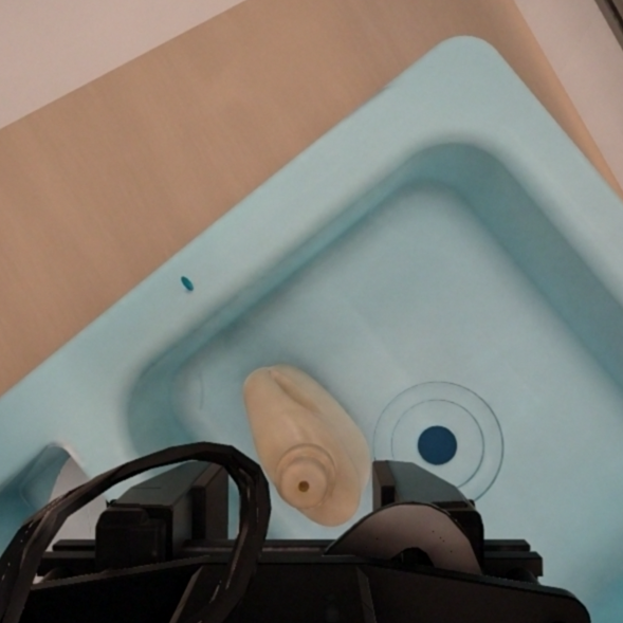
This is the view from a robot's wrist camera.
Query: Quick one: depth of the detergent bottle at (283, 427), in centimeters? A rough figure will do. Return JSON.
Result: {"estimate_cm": 18}
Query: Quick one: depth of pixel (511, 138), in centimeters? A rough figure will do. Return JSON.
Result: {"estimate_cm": 19}
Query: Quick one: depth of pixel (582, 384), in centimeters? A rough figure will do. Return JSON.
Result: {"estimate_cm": 25}
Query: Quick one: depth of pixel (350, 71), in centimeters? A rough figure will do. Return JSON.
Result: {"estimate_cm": 31}
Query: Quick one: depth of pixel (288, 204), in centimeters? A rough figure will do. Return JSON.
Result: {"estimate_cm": 20}
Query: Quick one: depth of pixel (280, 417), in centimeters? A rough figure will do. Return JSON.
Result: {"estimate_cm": 18}
